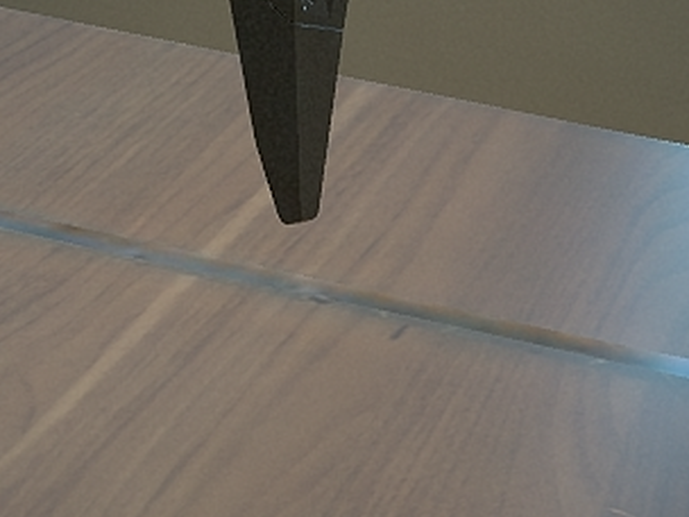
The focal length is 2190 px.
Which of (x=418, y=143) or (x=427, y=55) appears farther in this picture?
(x=427, y=55)

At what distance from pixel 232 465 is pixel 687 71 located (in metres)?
1.433

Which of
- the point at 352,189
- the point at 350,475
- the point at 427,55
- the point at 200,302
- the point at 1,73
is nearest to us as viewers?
the point at 350,475

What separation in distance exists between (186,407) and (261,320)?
6.9cm

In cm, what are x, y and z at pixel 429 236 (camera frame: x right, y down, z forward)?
(3.3, -0.8, 84.7)

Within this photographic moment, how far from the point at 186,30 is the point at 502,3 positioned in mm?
323

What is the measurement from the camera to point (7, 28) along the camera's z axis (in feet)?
3.325

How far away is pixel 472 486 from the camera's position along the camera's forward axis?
0.682 m

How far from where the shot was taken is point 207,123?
93.1cm

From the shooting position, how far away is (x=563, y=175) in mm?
915

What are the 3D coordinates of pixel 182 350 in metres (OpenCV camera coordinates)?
(-0.055, 0.031, 0.746)

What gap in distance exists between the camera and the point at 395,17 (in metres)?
2.106

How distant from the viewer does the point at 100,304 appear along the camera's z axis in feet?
2.528

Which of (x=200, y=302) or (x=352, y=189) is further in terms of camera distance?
(x=352, y=189)

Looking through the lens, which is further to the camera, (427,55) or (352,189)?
(427,55)

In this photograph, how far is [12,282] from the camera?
78.0 cm

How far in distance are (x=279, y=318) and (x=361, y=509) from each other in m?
0.126

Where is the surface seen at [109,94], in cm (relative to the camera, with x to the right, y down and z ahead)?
(-10.2, -7.1, 95.1)

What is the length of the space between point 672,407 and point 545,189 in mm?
180

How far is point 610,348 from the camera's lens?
77.6 cm

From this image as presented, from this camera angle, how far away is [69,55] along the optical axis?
0.989 metres

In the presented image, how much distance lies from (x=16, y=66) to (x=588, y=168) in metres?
0.256

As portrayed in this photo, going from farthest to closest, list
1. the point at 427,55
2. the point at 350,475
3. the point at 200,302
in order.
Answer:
the point at 427,55 → the point at 200,302 → the point at 350,475
